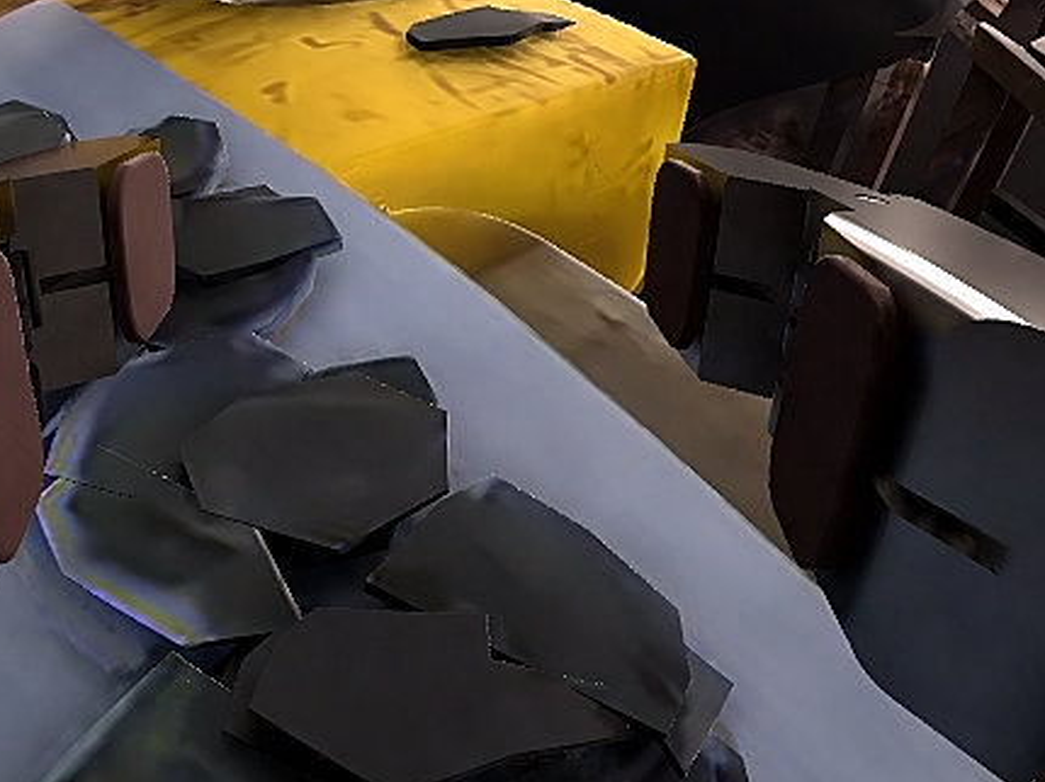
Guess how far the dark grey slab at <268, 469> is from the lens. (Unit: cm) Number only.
16.7
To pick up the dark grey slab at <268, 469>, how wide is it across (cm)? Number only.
5.7
